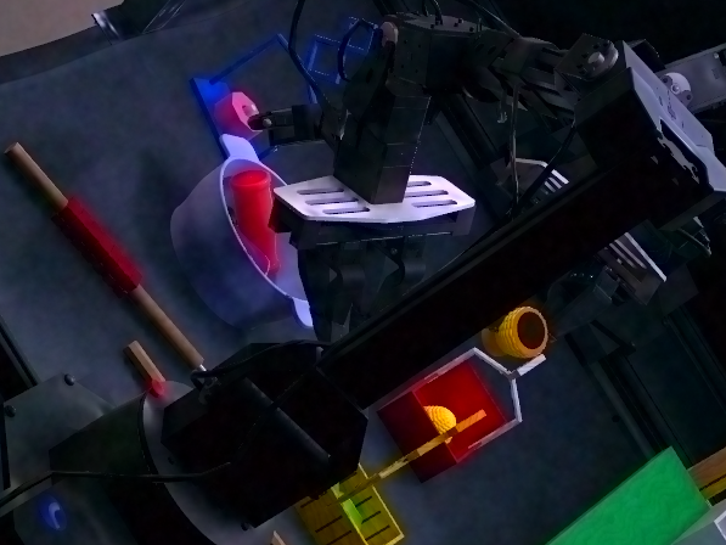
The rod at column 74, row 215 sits 2.64 metres from the camera.
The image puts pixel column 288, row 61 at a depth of 3.08 metres.
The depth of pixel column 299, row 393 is 2.35 metres.
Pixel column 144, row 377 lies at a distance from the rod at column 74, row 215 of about 0.12 metres.
